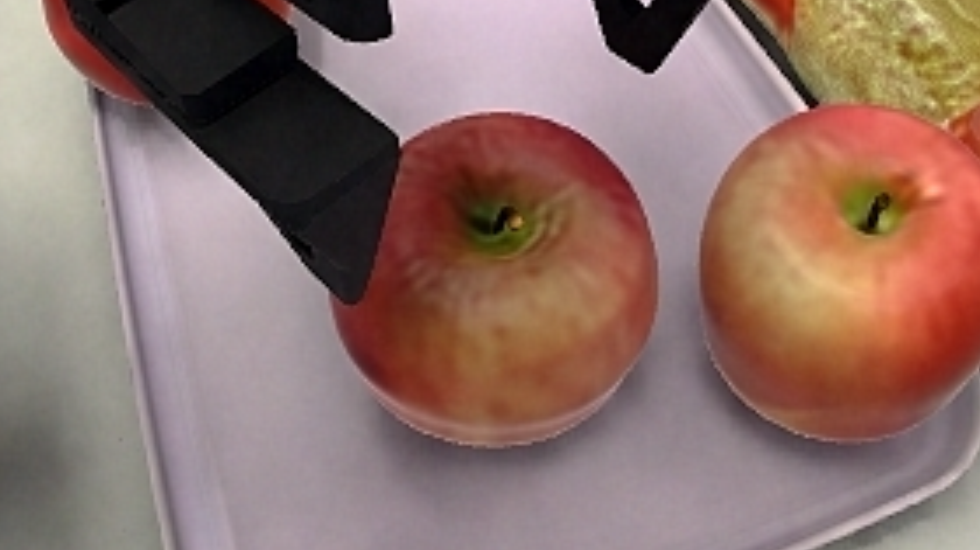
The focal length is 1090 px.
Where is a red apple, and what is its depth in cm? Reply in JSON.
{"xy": [558, 229], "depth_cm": 24.3}
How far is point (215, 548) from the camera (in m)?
0.27
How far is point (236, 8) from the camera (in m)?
0.16
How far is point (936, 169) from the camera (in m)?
0.23
